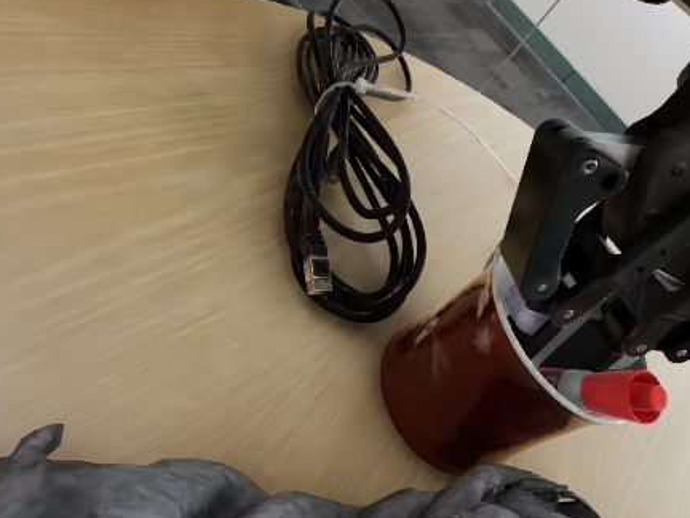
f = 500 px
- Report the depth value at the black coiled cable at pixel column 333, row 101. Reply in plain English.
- Close to 12.7 inches.
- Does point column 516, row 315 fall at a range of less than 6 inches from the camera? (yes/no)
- no
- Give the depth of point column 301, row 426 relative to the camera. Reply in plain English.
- The camera is 9.1 inches from point column 301, row 426.
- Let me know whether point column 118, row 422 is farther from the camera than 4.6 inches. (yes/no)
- yes
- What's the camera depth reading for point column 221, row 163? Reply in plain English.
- 11.8 inches from the camera.
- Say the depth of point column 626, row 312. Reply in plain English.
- 8.4 inches, roughly.
